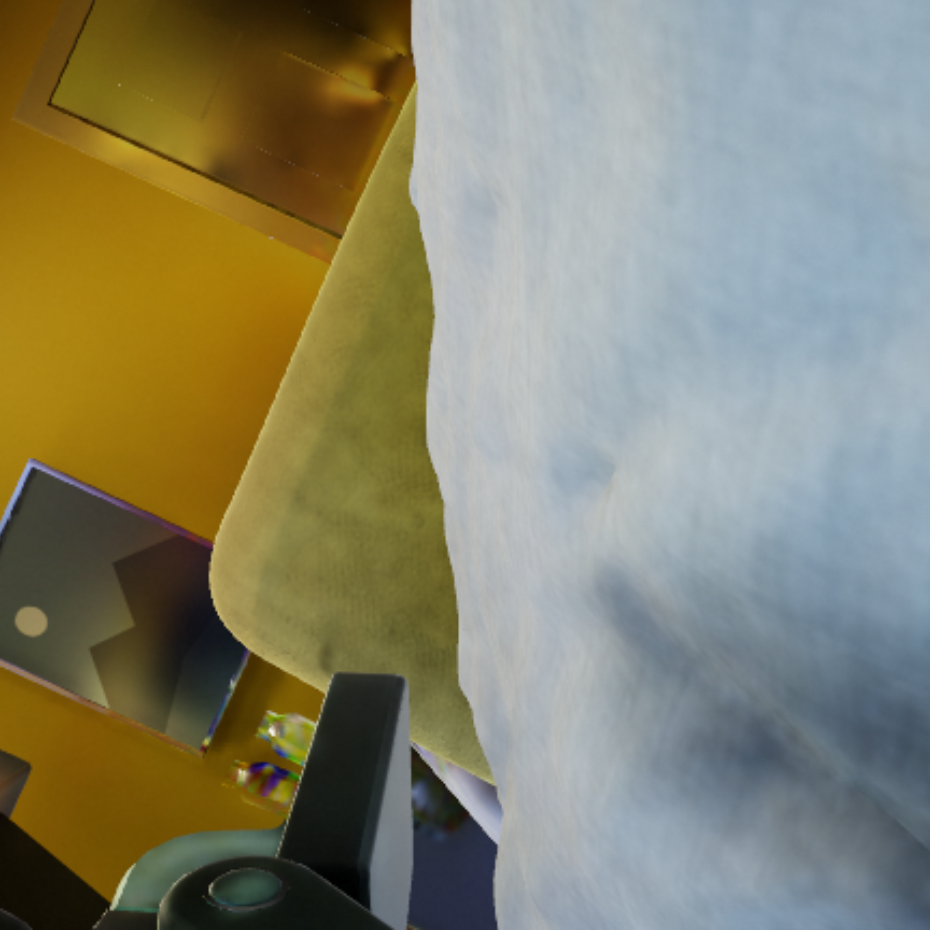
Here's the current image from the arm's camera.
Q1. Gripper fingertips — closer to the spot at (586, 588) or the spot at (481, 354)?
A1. spot at (586, 588)

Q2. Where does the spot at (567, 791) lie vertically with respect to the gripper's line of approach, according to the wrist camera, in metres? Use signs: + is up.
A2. -0.019

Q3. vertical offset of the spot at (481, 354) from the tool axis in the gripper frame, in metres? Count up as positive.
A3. 0.025

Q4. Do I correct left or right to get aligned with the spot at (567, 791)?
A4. left

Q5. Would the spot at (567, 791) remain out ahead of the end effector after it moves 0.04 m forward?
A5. No

